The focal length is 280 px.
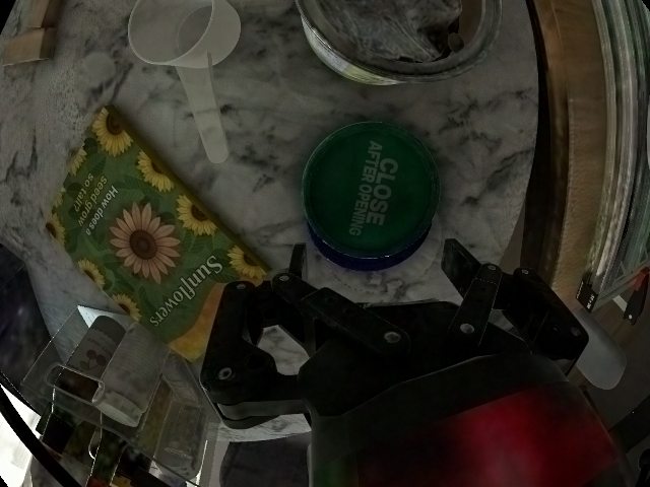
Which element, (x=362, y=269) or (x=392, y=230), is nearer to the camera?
(x=392, y=230)

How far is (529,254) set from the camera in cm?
32.1

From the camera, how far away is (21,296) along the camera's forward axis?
0.641ft

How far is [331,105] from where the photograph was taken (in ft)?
0.481

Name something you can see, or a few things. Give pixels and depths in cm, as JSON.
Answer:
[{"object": "small translucent cup", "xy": [193, 31], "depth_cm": 11.7}, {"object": "sunflower book", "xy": [123, 248], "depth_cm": 17.3}, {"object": "clear condiment organizer", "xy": [155, 419], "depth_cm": 18.1}, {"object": "green plastic can lid", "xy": [352, 189], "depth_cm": 16.2}]

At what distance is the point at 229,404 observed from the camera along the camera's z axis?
0.068m

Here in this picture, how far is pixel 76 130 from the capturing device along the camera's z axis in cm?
13.8

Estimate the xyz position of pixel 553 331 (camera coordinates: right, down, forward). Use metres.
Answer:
(0.083, 0.032, 0.073)

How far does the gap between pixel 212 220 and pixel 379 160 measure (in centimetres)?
11.3

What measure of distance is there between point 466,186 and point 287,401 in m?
0.173

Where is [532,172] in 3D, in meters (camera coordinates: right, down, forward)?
(0.259, -0.088, 0.268)

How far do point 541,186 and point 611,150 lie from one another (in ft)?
0.344

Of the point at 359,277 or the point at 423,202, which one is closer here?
the point at 423,202

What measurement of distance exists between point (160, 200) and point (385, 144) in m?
0.148

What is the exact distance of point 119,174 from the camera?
0.487 ft

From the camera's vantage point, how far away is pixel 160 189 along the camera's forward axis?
15.7 centimetres

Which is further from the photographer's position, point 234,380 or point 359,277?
point 359,277

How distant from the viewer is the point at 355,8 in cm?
7.9
